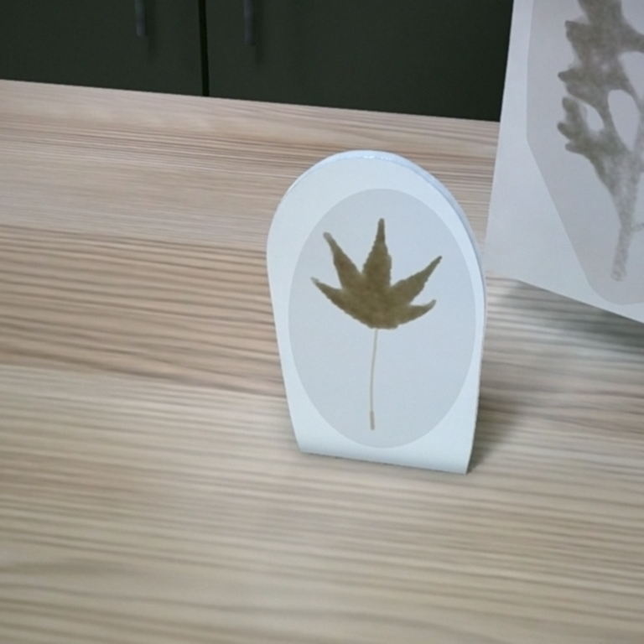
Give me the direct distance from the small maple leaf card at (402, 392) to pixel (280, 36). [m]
approx. 0.896 meters
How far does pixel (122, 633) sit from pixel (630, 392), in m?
approx. 0.172 meters
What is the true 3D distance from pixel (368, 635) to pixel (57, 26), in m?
approx. 1.027 meters
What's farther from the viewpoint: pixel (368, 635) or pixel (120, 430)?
pixel (120, 430)
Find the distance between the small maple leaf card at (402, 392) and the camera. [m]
approx. 0.369 meters
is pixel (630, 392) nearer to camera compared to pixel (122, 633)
nope
